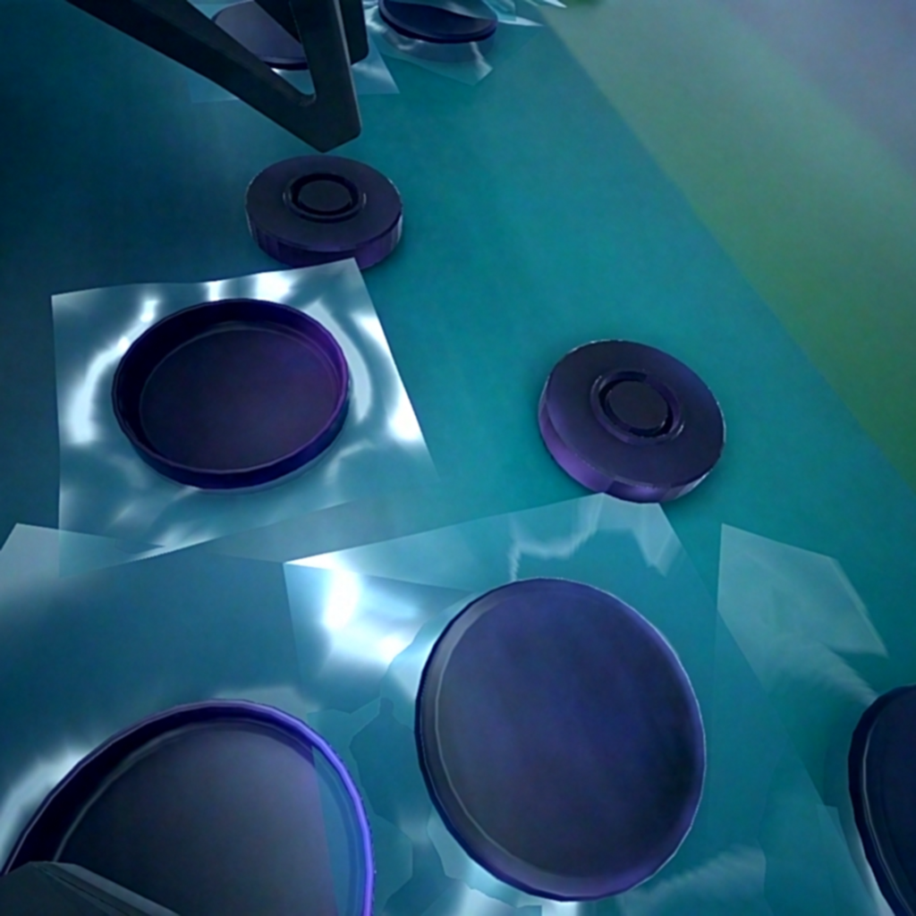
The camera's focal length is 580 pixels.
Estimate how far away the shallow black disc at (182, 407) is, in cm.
15.4
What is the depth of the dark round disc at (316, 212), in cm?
19.7
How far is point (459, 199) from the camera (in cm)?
23.5
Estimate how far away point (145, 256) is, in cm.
19.6
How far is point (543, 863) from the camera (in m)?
0.108
